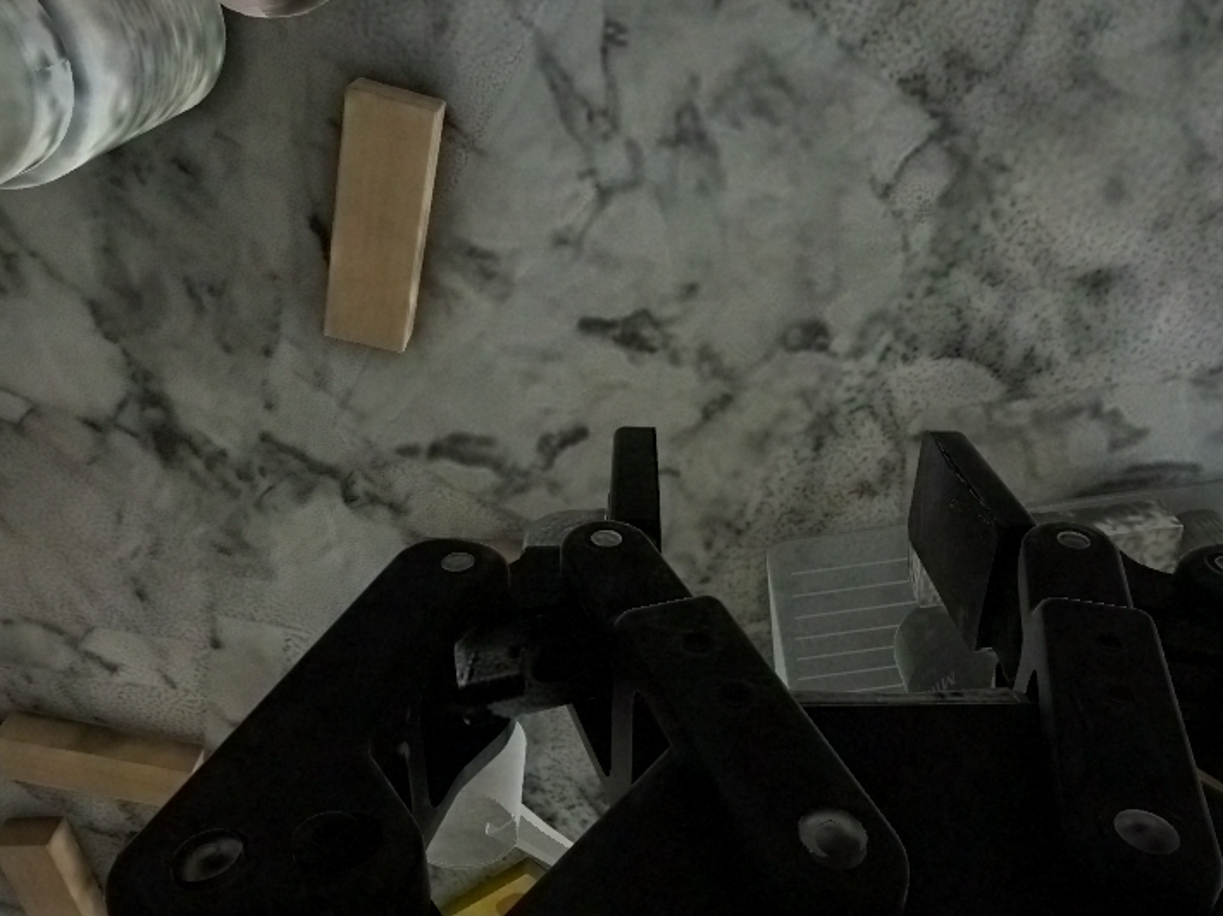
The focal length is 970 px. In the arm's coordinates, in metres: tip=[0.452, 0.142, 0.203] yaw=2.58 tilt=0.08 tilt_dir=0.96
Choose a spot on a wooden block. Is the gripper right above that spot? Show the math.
Wooden block: at (367, 252)
Where the gripper would land: (713, 218)
Gap right in the picture ≈ -0.103 m
Gap up in the picture ≈ -0.009 m
Picture right, in the arm's axes = (cos(yaw), sin(yaw)) = (cos(2.58), sin(2.58)) = (-0.846, 0.533)
Picture up, in the arm's axes = (-sin(yaw), cos(yaw)) = (-0.533, -0.846)
Move = gap right × picture right + gap up × picture up = -0.103 × (-0.846, 0.533) + (-0.009) × (-0.533, -0.846) = (0.092, -0.047) m
New position = tip + move = (0.452, 0.142) + (0.092, -0.047) = (0.544, 0.095) m
Distance to move = √(0.092² + (-0.047)²) = 0.103 m
Lined up (within 0.02 m)? 0.103 ≥ 0.02, so no
